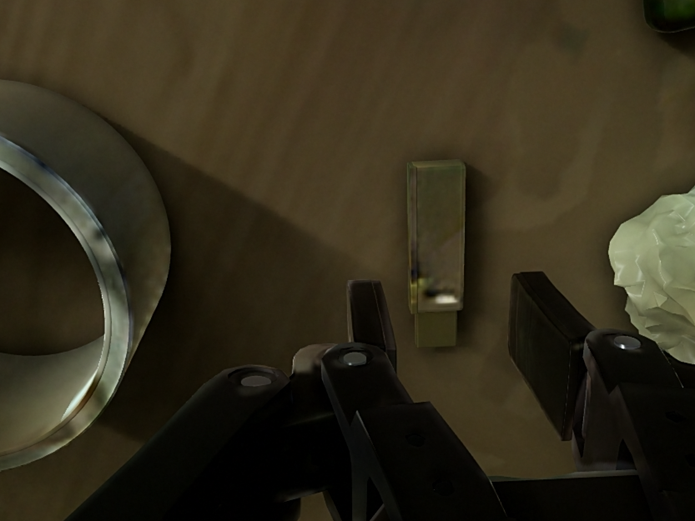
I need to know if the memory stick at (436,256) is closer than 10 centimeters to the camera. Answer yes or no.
no
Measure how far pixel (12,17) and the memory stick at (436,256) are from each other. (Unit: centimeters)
12.9 centimeters
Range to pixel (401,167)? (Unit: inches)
8.0 inches
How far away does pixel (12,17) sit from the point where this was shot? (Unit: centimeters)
18.3 centimeters
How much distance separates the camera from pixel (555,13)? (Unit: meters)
0.190 meters
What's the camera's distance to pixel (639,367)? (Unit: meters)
0.118 meters
